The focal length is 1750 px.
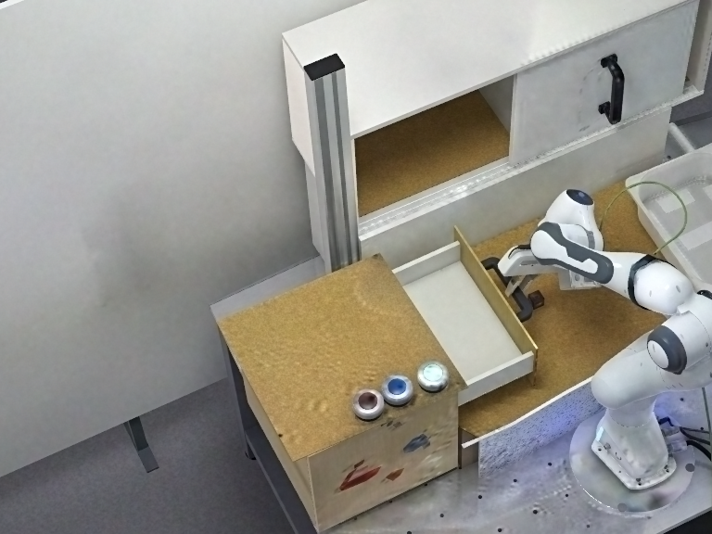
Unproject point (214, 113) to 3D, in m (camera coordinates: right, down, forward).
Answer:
(-0.346, -0.375, 4.287)

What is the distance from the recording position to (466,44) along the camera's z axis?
4.094m

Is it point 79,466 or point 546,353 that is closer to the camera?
point 546,353

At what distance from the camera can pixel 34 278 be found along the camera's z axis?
4.459 metres

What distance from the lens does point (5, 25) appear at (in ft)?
12.275

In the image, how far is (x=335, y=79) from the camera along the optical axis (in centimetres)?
371.0

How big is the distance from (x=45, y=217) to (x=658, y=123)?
1568 millimetres

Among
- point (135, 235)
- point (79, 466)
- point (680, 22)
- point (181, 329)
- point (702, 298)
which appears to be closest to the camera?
point (702, 298)

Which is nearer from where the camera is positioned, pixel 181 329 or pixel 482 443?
pixel 482 443

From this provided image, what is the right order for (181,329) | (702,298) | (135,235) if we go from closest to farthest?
(702,298), (135,235), (181,329)

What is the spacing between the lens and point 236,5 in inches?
158.52

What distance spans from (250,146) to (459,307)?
672 mm

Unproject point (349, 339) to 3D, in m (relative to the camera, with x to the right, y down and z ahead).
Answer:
(-0.014, 0.172, 4.142)

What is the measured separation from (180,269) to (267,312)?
23.48 inches

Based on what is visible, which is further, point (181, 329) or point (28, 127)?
point (181, 329)

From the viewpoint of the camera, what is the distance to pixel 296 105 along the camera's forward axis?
427.8 centimetres

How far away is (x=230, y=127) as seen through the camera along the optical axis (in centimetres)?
435.6

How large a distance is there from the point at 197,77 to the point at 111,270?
26.71 inches

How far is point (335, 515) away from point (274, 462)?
86.3cm

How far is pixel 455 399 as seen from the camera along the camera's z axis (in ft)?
13.455

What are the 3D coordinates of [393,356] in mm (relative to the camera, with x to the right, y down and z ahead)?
(88, 210, 4111)

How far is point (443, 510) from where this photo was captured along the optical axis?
4.341 meters

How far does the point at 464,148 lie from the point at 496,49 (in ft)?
1.280
